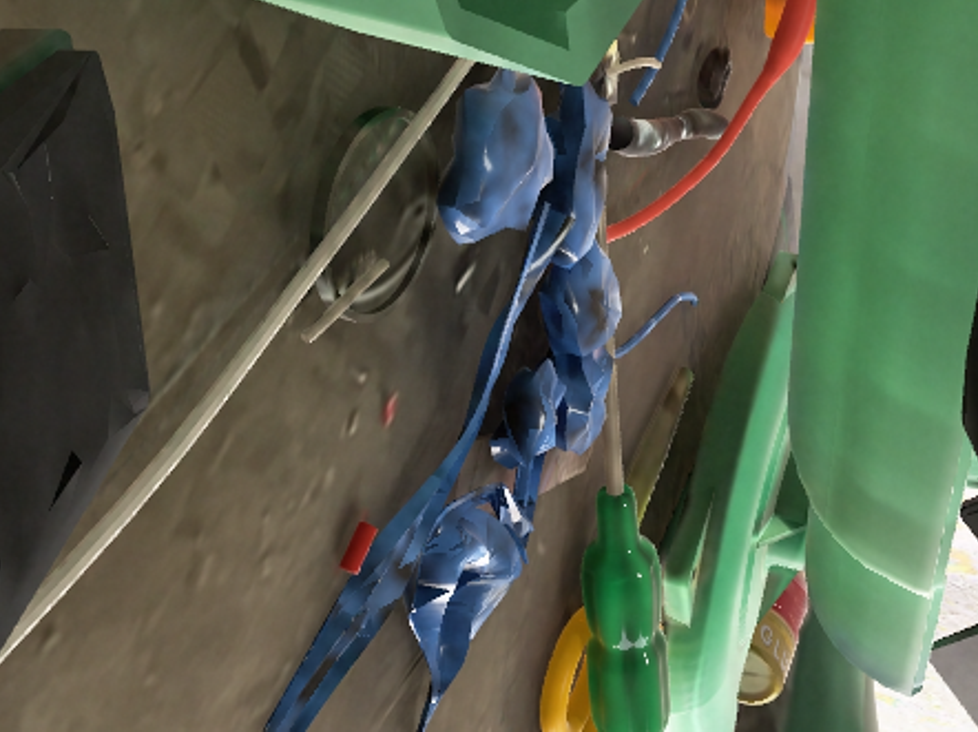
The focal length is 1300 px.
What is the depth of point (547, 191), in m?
0.260
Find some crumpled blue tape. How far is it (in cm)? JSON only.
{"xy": [496, 113], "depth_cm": 22.1}
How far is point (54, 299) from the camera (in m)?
0.069
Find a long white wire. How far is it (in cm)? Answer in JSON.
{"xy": [125, 503], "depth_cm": 16.0}
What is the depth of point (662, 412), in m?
0.391
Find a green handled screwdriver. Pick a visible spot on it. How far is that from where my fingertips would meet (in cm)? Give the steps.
Where the fingertips would meet: at (558, 243), depth ≈ 8.1 cm
Green handled screwdriver: at (642, 702), depth ≈ 34.5 cm
Ahead = object depth - fingertip depth = 34.5 - 8.1 = 26.4 cm
Right of the fingertips ≈ 1.6 cm
Down from the fingertips ≈ 11.3 cm
Distance = √(ahead² + right² + down²) = √(26.4² + 1.6² + 11.3²) = 28.8 cm
